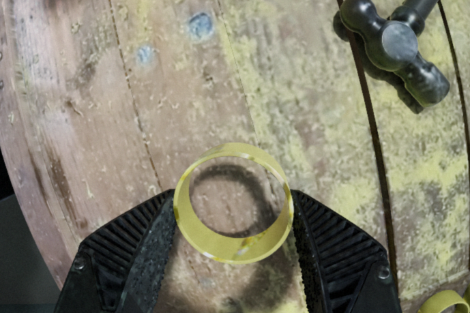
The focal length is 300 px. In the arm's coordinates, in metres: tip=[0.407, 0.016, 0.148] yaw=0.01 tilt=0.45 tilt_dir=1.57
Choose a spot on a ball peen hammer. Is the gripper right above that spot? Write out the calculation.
Ball peen hammer: at (398, 47)
Spot straight below the gripper: (243, 161)
Gap right in the picture: about 0.096 m
Gap up in the picture: about 0.076 m
Picture right, in the arm's axes = (cos(yaw), sin(yaw)) = (cos(0.01), sin(0.01)) = (1.000, 0.010)
Picture up, in the arm's axes = (-sin(yaw), cos(yaw)) = (-0.010, 1.000)
Move = gap right * picture right + gap up * picture up = 0.096 * (1.000, 0.010) + 0.076 * (-0.010, 1.000) = (0.095, 0.077) m
New position = tip + move = (0.407, 0.016) + (0.095, 0.077) = (0.502, 0.093) m
Distance to move = sqrt(0.095^2 + 0.077^2) = 0.122 m
Lined up (within 0.02 m)? 0.122 >= 0.02, so no
